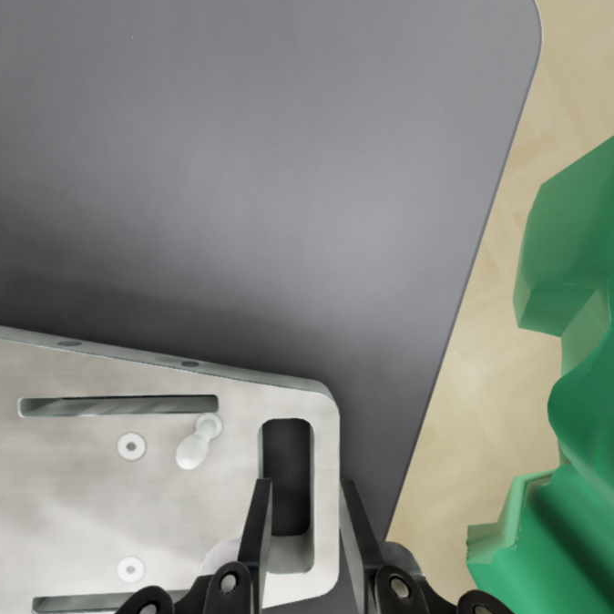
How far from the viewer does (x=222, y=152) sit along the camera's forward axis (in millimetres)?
134

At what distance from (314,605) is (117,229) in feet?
0.895

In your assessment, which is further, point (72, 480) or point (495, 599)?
point (72, 480)

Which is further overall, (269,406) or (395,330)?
(395,330)

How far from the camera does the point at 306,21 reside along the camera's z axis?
142 mm

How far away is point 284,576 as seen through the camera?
4.27 inches

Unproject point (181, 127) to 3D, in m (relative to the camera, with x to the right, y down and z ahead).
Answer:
(-0.077, -0.107, 0.132)

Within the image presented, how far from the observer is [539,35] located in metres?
0.156

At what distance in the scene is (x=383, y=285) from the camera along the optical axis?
0.142m

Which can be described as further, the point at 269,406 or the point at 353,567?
the point at 269,406

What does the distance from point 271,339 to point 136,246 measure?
101 mm

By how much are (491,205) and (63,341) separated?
0.887ft

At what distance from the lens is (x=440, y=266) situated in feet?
0.478

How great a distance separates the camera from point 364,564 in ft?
0.204

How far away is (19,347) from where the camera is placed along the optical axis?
9.7 centimetres

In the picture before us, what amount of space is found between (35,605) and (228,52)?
1.085 ft

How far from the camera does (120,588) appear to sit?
99 millimetres

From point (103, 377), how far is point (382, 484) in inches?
6.98

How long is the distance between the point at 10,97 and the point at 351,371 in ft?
0.858

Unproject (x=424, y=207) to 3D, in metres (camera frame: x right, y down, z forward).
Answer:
(0.074, -0.061, 0.146)

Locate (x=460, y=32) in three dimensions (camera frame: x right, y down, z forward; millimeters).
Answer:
(94, -168, 151)
